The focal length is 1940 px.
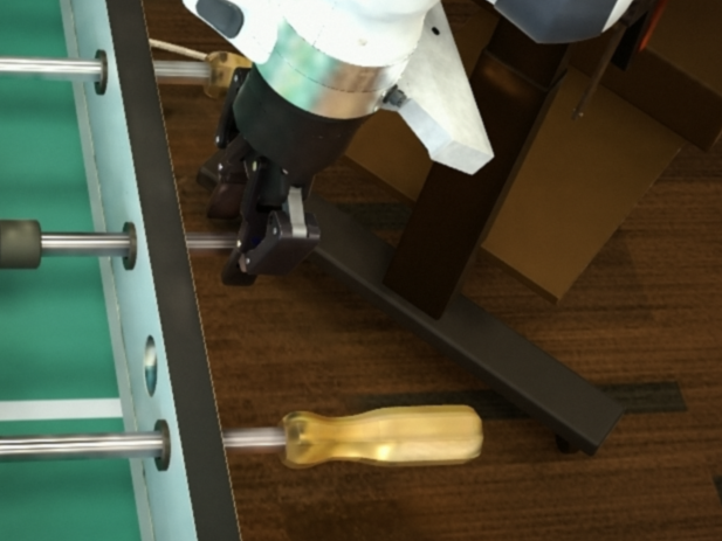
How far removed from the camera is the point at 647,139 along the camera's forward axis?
2.320 m

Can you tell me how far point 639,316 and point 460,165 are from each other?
51.94 inches

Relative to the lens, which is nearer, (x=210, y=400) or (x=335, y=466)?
(x=210, y=400)

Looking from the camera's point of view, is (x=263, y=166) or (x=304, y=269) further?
(x=304, y=269)

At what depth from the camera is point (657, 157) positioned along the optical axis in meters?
2.305

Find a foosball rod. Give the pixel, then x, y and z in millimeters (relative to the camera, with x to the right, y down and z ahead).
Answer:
[26,238], at (-207, -20, 1203)

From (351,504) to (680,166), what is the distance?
0.755 metres

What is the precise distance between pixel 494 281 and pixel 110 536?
1.262m

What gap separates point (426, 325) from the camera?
2210 mm

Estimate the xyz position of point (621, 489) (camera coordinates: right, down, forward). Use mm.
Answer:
(304, 255, 2263)

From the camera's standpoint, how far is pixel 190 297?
118.5cm

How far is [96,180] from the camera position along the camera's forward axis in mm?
1342

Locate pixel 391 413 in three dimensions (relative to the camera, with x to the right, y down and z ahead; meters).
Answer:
(0.019, 0.088, 1.195)

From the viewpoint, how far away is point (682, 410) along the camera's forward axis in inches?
92.87

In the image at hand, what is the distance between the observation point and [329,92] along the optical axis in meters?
1.094

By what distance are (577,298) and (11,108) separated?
3.851ft

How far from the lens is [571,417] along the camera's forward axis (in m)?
2.181

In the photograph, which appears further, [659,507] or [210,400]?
[659,507]
